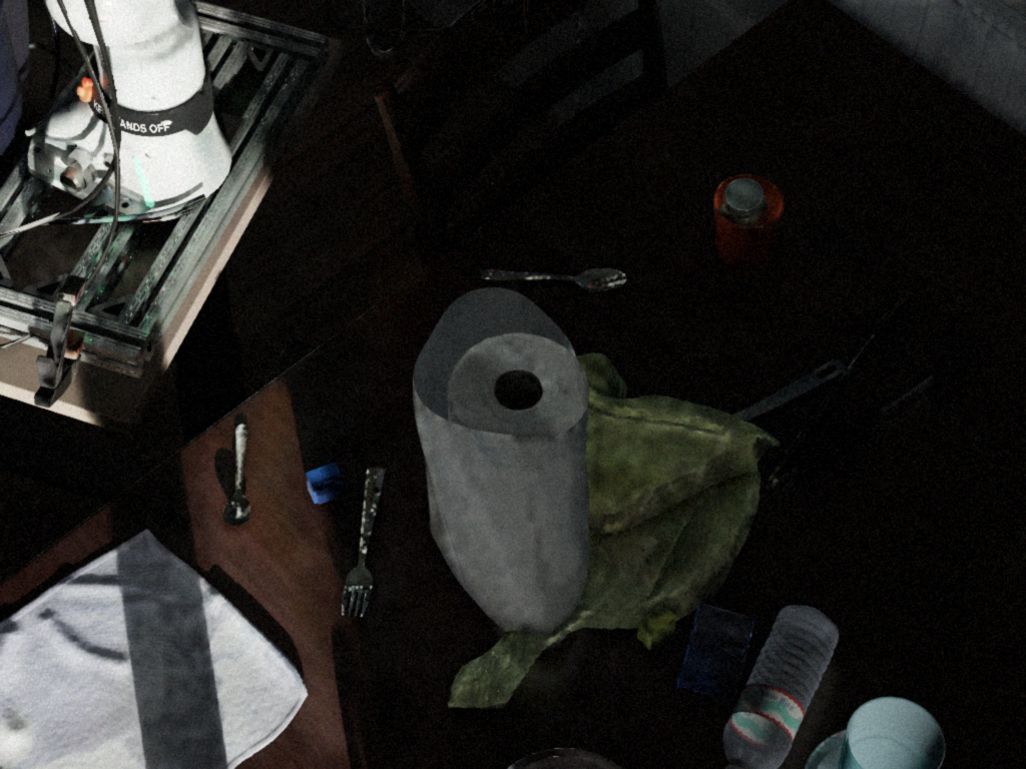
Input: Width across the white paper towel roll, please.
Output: 0.15 m
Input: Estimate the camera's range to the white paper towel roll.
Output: 1.92 m
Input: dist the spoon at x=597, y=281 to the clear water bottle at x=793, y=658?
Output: 0.53 m
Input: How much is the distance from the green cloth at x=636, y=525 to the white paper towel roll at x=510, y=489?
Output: 0.25 m
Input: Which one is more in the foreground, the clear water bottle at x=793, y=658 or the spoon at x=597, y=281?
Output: The clear water bottle
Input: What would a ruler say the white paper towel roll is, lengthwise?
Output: 0.33 m
